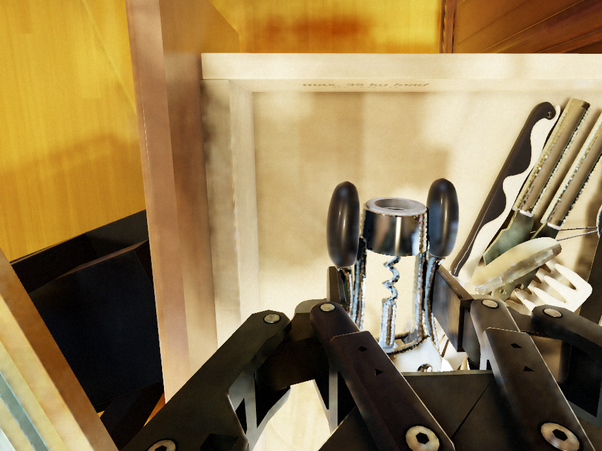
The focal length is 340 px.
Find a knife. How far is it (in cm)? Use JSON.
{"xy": [538, 116], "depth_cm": 27.2}
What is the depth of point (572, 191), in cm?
27.4
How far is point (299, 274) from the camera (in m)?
0.299
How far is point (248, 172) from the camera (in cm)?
25.8
